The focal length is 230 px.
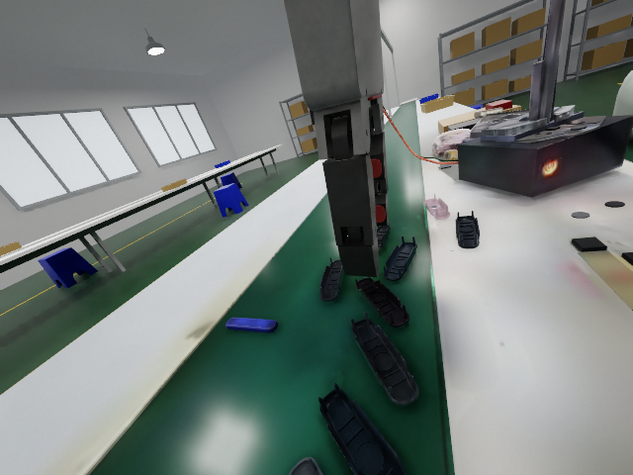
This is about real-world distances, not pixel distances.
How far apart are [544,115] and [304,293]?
468mm

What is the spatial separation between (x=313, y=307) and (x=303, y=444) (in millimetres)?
147

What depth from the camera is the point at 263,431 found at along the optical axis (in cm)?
19.5

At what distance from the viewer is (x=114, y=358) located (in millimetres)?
335

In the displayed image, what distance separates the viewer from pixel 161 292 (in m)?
0.479

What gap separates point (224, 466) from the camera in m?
0.182

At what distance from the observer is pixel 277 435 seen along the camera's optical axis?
0.621ft

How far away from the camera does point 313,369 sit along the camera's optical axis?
0.231m

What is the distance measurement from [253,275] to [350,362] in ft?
0.833

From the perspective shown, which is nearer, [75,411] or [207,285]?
[75,411]

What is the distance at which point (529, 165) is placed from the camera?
34.5 cm

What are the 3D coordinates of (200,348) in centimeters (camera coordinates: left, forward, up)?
(15.3, 30.5, -14.7)

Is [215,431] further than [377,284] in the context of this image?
No

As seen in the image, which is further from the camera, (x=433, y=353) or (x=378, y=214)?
(x=378, y=214)

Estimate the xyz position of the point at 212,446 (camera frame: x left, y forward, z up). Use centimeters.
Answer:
(8.9, 19.7, -17.8)

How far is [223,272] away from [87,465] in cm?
29.6

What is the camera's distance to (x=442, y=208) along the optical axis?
42.5 centimetres
